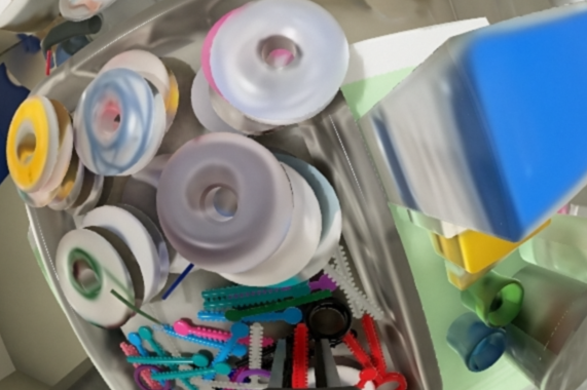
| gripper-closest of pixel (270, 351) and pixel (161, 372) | Pixel (270, 351). |
